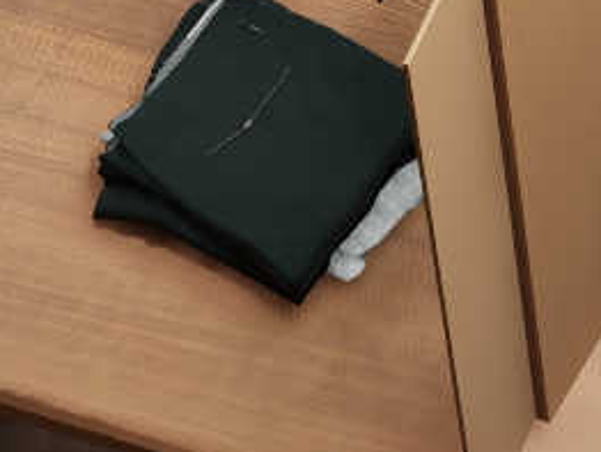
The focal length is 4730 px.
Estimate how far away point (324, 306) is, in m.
4.47
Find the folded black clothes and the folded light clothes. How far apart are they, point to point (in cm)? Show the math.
Folded black clothes: at (244, 95), depth ≈ 453.7 cm
Folded light clothes: at (372, 226), depth ≈ 450.0 cm
Offset in the image plane ≈ 17.6 cm
Depth offset = 453.7 − 450.0 = 3.7 cm
Straight-line distance = √(offset in the image plane² + depth offset²) = √(17.6² + 3.7²) = 18.0 cm
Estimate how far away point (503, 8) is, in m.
3.85
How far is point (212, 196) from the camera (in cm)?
447.2
